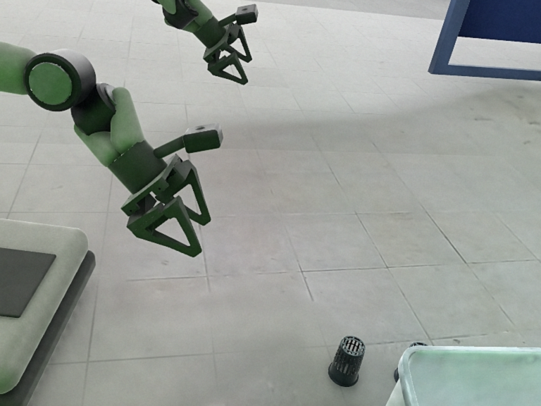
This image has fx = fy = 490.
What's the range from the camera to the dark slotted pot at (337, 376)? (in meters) 1.23 m
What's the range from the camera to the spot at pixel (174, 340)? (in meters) 1.27 m
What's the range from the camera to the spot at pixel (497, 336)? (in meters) 1.45 m
